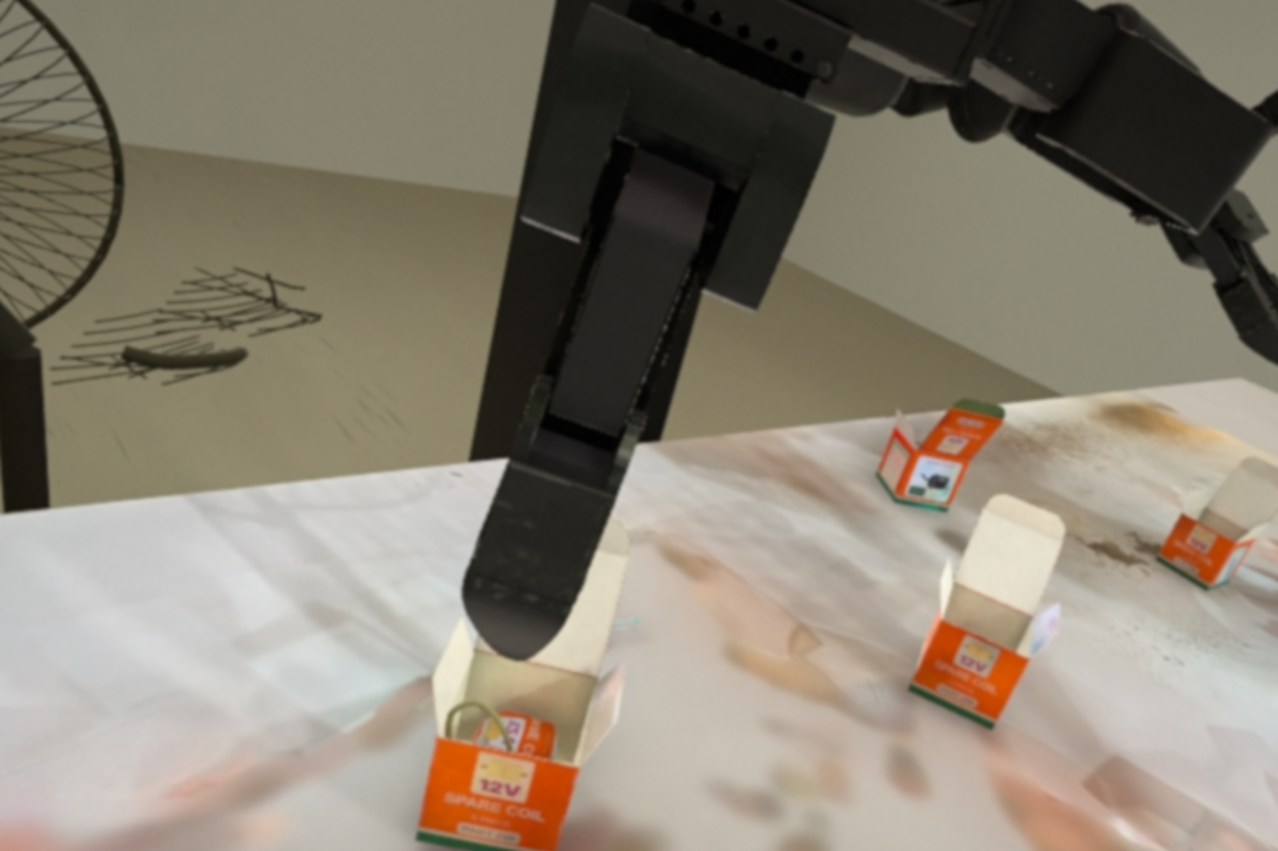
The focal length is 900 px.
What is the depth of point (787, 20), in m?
0.188
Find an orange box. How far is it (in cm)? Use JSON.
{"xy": [997, 594], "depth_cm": 50.1}
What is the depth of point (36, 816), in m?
0.280
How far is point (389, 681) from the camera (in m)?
0.376
